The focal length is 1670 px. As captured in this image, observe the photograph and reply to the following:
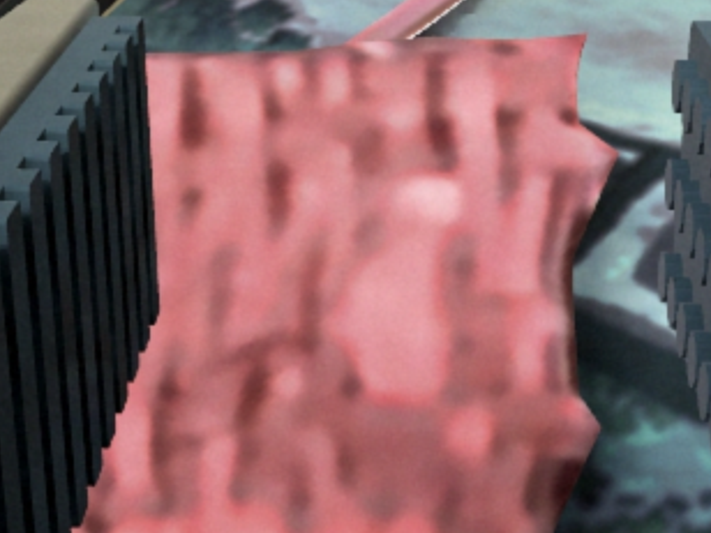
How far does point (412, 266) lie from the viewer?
0.20 meters

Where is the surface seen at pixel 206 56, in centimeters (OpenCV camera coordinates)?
(-1.9, -2.7, 21.5)

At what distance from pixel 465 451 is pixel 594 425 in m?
0.01

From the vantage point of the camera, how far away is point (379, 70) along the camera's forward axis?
0.668 ft

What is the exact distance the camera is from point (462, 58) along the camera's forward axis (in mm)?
202

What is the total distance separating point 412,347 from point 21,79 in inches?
4.49

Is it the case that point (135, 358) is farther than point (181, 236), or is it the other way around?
point (181, 236)

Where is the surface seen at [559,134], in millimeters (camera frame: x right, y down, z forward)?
(24, -15, 196)

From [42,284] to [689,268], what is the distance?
0.04 m

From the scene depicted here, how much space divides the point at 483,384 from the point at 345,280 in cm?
2.2

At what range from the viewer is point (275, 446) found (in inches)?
7.63

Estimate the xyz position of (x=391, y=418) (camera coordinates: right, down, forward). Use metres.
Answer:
(0.004, 0.017, 0.191)

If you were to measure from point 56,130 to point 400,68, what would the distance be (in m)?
0.13

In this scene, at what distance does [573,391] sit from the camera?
0.611 ft

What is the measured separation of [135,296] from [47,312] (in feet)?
0.08

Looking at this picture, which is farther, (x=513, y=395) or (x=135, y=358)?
(x=513, y=395)

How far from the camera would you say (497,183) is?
0.20 m

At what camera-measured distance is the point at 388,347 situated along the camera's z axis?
195 millimetres

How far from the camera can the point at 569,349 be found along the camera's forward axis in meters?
0.19

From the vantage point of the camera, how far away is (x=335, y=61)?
206mm
